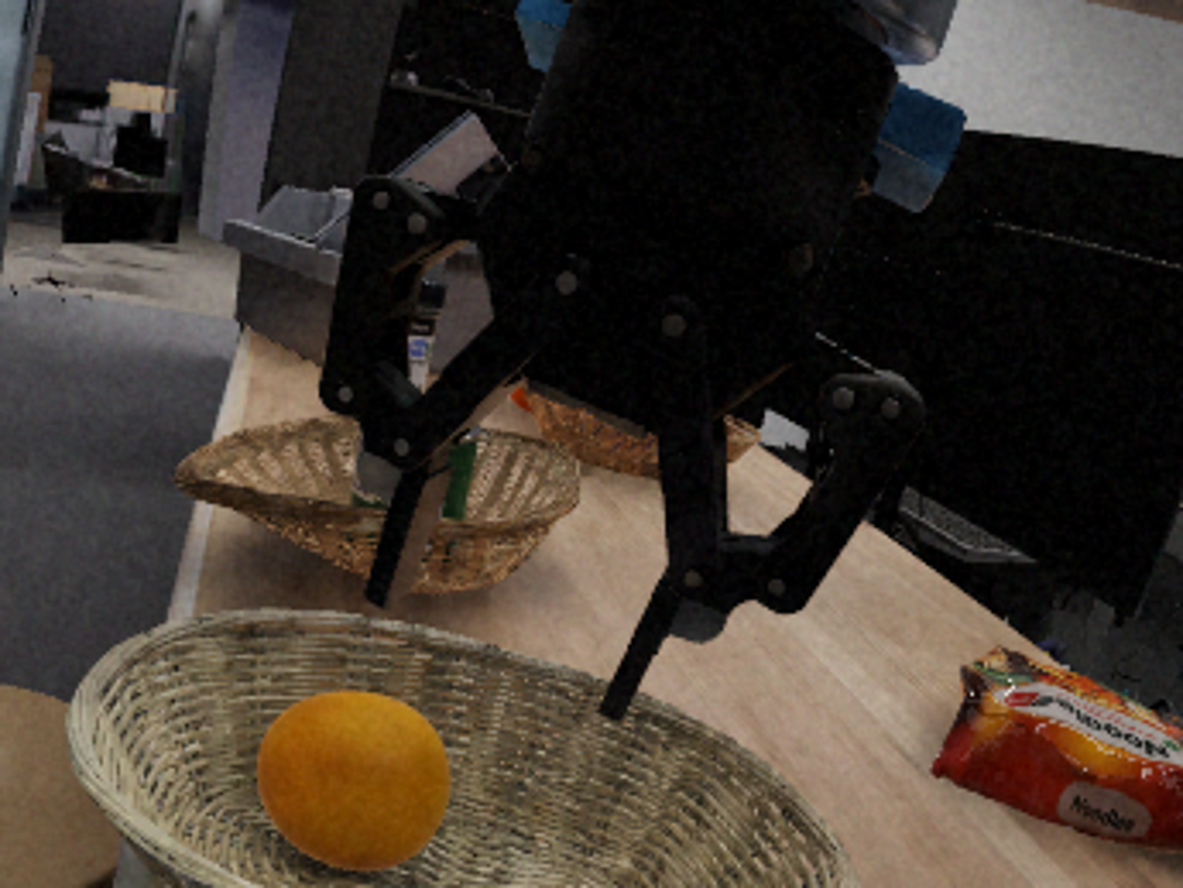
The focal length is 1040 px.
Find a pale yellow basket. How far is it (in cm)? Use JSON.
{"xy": [704, 828], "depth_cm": 33.1}
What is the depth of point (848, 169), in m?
0.202
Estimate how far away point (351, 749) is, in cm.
28.2
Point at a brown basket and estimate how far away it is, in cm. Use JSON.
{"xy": [310, 516], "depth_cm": 44.8}
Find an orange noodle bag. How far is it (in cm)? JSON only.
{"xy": [1174, 793], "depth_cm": 42.4}
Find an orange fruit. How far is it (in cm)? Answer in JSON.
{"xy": [378, 759], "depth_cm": 28.2}
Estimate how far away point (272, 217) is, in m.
1.150
